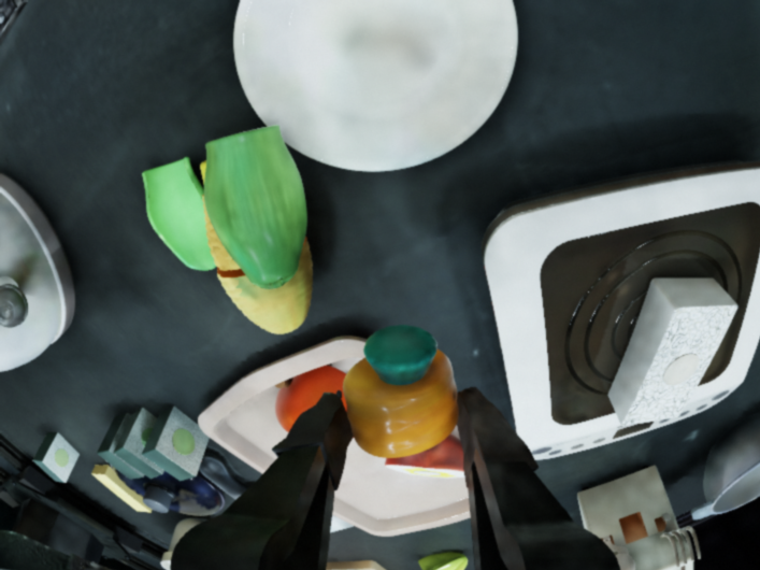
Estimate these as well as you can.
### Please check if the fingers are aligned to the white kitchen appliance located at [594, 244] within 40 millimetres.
no

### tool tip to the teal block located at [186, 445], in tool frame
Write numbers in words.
one hundred fifty millimetres to the left / one hundred three millimetres down / fifty-nine millimetres forward

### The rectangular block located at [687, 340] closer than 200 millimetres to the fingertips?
yes

